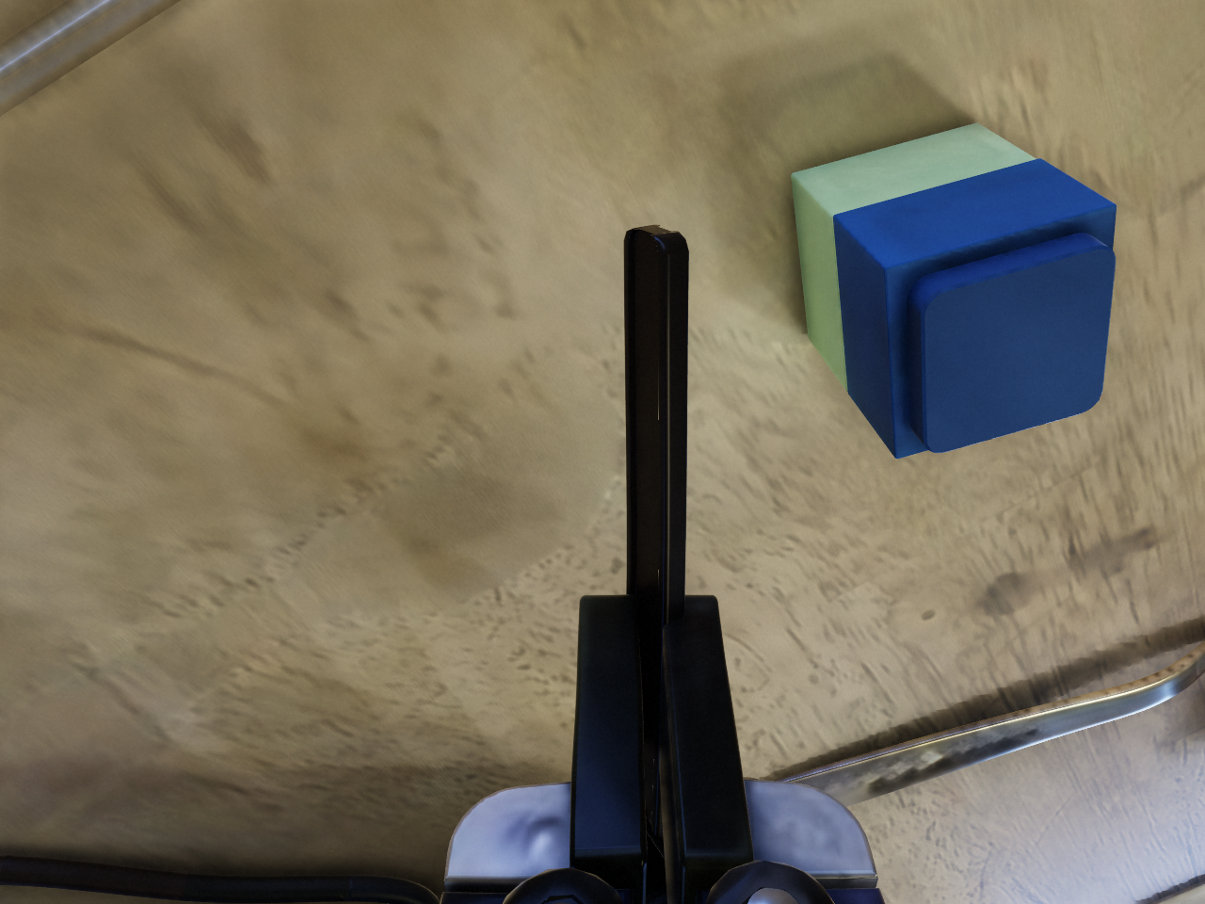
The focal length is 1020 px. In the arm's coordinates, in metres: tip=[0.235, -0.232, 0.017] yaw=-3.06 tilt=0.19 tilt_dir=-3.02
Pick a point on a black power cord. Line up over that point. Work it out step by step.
Black power cord: at (78, 880)
Going straight down, the gripper lands at: (568, 401)
Offset right in the picture: about -0.109 m
Offset up in the picture: about -0.102 m
Picture right, in the arm's axes = (cos(yaw), sin(yaw)) = (cos(-3.06), sin(-3.06)) = (-0.997, -0.082)
Picture up, in the arm's axes = (-sin(yaw), cos(yaw)) = (0.082, -0.997)
Move = offset right * picture right + offset up * picture up = -0.109 * (-0.997, -0.082) + (-0.102) * (0.082, -0.997) = (0.100, 0.111) m
Goal = tip + move = (0.235, -0.232) + (0.100, 0.111) = (0.335, -0.121) m
Length of the move = sqrt(0.100^2 + 0.111^2) = 0.149 m
Lined up before the move (within 0.02 m)? 0.149 >= 0.02, so no
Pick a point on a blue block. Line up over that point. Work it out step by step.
Blue block: at (1027, 250)
Going straight down, the gripper lands at: (568, 401)
Offset right in the picture: about 0.055 m
Offset up in the picture: about 0.041 m
Picture right, in the arm's axes = (cos(yaw), sin(yaw)) = (cos(-3.06), sin(-3.06)) = (-0.997, -0.082)
Picture up, in the arm's axes = (-sin(yaw), cos(yaw)) = (0.082, -0.997)
Move = offset right * picture right + offset up * picture up = 0.055 * (-0.997, -0.082) + 0.041 * (0.082, -0.997) = (-0.051, -0.045) m
Goal = tip + move = (0.235, -0.232) + (-0.051, -0.045) = (0.184, -0.277) m
Length of the move = sqrt((-0.051)^2 + (-0.045)^2) = 0.068 m
Lined up before the move (within 0.02 m)? 0.068 >= 0.02, so no
